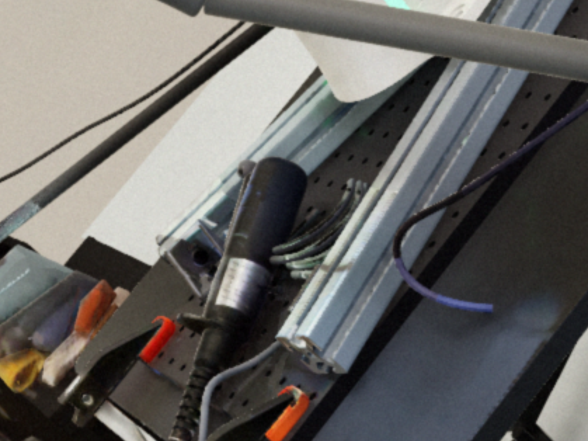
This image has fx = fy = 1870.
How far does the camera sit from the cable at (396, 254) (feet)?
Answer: About 3.7ft
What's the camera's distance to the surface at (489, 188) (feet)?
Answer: About 4.0ft
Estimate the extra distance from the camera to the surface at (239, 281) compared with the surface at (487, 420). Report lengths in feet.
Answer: About 0.9ft
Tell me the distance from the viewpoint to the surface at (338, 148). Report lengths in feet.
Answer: About 4.8ft
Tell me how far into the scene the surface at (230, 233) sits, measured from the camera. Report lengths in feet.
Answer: About 4.4ft
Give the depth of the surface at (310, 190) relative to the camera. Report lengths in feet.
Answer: About 4.7ft
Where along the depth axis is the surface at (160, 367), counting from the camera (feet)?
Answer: About 4.6ft
